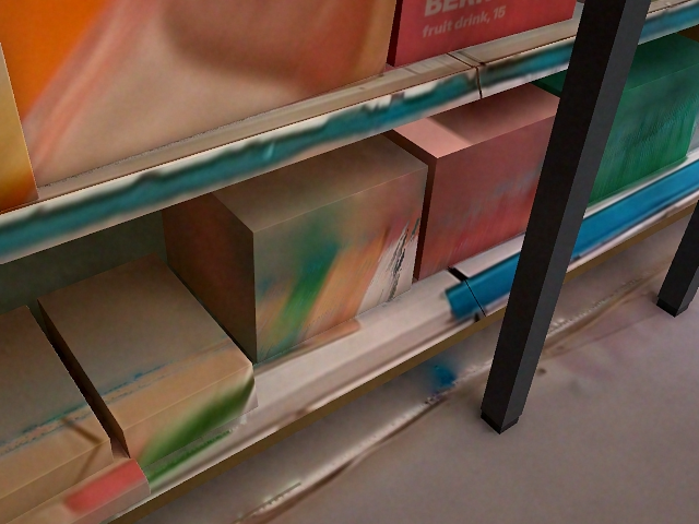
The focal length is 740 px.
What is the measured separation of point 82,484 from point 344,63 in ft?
1.712

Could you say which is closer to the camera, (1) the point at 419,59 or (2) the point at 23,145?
(2) the point at 23,145

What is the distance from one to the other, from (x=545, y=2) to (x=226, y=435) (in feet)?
2.246

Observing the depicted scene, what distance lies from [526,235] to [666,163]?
2.015ft

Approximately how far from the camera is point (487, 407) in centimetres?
111.0

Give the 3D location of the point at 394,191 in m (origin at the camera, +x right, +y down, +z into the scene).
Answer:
(0.057, -0.088, 0.922)

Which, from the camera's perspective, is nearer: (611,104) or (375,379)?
(611,104)

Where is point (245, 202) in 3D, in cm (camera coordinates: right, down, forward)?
(-12.0, -6.8, 85.0)

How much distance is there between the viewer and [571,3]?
3.299 ft

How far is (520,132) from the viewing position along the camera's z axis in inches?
40.75

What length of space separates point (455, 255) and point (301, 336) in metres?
0.286

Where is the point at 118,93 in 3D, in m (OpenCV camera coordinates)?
(-0.200, -0.146, 0.640)

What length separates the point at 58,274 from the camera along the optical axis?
105.2 cm

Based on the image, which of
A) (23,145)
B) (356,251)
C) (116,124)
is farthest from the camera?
(356,251)

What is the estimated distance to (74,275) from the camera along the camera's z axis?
3.453 feet

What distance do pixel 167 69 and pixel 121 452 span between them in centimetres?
41.1

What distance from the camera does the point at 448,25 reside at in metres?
0.880

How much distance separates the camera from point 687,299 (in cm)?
133.1

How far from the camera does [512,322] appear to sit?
995mm

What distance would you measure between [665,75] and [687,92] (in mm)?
106

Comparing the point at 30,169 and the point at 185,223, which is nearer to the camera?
the point at 30,169

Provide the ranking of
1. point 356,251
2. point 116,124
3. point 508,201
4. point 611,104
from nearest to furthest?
point 116,124, point 611,104, point 356,251, point 508,201

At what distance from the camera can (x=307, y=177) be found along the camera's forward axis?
2.950ft
